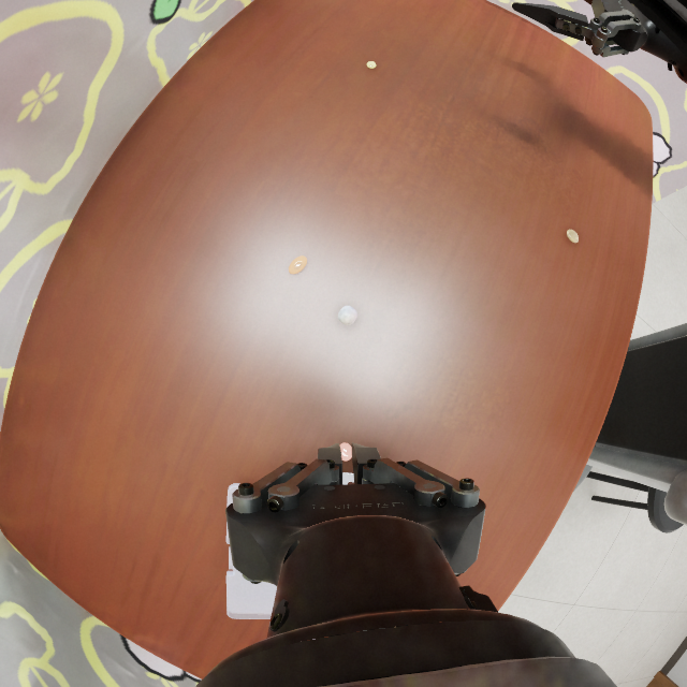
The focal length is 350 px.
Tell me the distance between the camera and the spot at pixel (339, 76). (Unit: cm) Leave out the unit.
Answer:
30.0
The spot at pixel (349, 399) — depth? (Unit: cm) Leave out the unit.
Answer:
28.2
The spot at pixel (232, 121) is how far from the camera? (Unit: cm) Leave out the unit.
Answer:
29.4
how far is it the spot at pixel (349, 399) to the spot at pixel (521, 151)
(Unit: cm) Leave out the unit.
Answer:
30.9
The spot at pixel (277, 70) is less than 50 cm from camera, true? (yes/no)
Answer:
yes
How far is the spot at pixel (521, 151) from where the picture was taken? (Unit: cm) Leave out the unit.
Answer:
29.9
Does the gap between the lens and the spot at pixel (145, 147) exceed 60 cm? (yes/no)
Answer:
no
